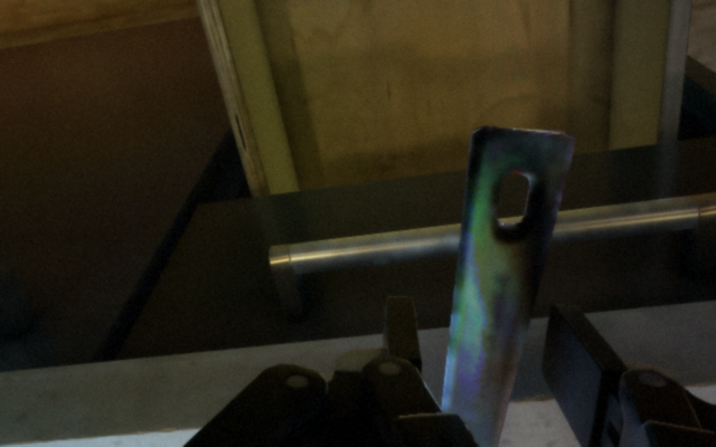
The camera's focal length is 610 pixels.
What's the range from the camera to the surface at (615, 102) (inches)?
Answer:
17.2
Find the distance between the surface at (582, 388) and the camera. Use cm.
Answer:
14.1
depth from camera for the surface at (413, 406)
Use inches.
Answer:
4.3
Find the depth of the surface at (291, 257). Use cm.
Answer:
24.0
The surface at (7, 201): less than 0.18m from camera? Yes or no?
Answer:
No
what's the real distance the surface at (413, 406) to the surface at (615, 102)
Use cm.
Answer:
38.9
